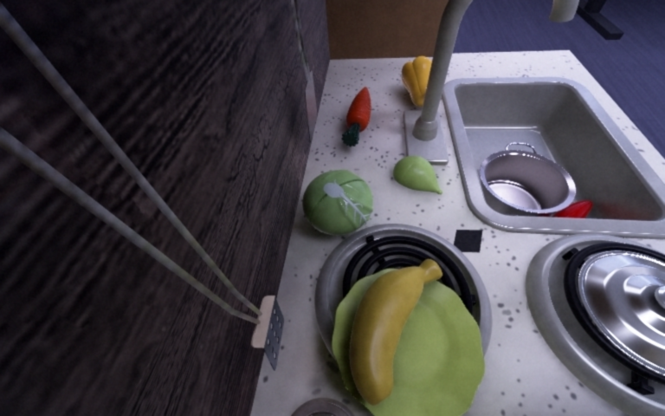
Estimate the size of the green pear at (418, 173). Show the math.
Real size ≈ 4.5 cm
Opposite edges: (393, 169), (436, 176)
Size in pixels = sqrt((436 - 393)^2 + (176 - 169)^2) = 44 px
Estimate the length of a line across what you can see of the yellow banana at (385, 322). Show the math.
Real size ≈ 8.3 cm
Opposite edges: (357, 389), (410, 267)
Size in pixels = sqrt((410 - 357)^2 + (389 - 267)^2) = 133 px
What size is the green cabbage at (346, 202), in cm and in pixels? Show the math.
Real size ≈ 6.4 cm
Opposite edges: (302, 202), (373, 202)
Size in pixels = 373 - 302 = 71 px
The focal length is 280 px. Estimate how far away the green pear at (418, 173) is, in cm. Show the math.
Depth = focal length * real size / size in pixels = 280 * 4.5 / 44 = 28.6 cm
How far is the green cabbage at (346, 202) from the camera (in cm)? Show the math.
Depth = focal length * real size / size in pixels = 280 * 6.4 / 71 = 25.2 cm
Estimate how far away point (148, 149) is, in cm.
9.3
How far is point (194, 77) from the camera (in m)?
0.12
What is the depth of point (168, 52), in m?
0.10
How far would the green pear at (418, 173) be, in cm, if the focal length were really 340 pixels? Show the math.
Depth = focal length * real size / size in pixels = 340 * 4.5 / 44 = 34.8 cm
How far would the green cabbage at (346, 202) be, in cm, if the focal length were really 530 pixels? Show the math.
Depth = focal length * real size / size in pixels = 530 * 6.4 / 71 = 47.8 cm
